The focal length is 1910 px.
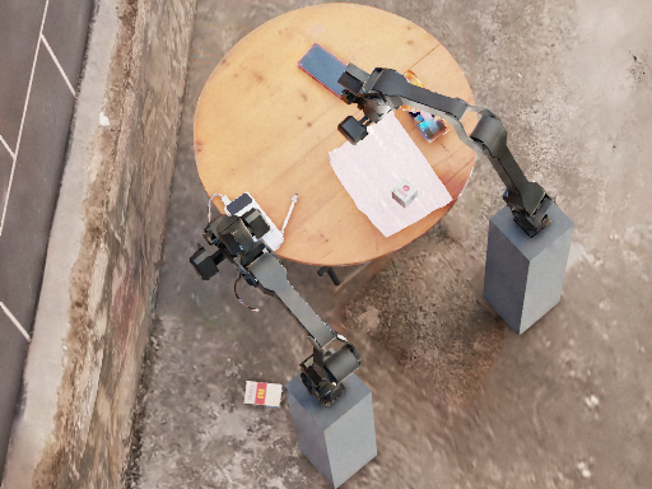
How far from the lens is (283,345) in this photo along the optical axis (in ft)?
16.253

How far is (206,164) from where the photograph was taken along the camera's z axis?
453.2 cm

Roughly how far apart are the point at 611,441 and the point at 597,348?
247 millimetres

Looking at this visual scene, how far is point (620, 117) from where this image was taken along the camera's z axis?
5117 mm

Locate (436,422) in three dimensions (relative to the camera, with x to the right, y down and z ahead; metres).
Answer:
(0.280, 0.452, 4.861)

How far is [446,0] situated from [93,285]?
4.644 feet

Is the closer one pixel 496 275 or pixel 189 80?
pixel 496 275

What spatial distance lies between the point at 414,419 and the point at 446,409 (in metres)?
0.085

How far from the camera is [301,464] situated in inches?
190.64

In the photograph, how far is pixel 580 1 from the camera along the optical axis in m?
5.250

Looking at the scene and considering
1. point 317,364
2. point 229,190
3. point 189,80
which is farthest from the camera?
point 189,80

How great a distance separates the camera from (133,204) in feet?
15.593

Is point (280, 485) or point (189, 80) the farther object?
point (189, 80)

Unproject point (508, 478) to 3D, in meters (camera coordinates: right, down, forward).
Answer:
(0.459, 0.587, 4.803)

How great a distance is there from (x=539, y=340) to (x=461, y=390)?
0.240 metres

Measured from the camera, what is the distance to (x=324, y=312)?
4.979 m

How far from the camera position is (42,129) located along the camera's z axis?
4.315 meters
